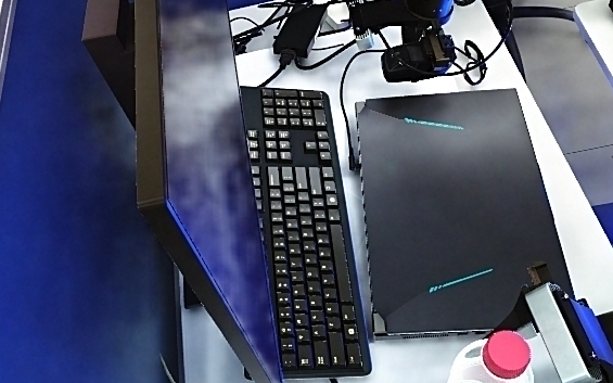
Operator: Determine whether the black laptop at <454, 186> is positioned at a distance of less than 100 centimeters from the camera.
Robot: yes
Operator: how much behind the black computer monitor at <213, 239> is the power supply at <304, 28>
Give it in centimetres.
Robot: around 63.8 centimeters
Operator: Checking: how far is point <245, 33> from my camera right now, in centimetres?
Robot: around 101.3 centimeters
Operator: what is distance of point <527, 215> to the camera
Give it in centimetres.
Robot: around 73.7 centimeters
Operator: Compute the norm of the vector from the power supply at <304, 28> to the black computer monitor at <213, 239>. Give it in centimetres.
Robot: around 70.7 centimeters
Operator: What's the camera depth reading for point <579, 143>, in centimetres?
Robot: around 176.9 centimeters
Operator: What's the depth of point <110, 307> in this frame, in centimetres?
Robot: around 59.1 centimeters
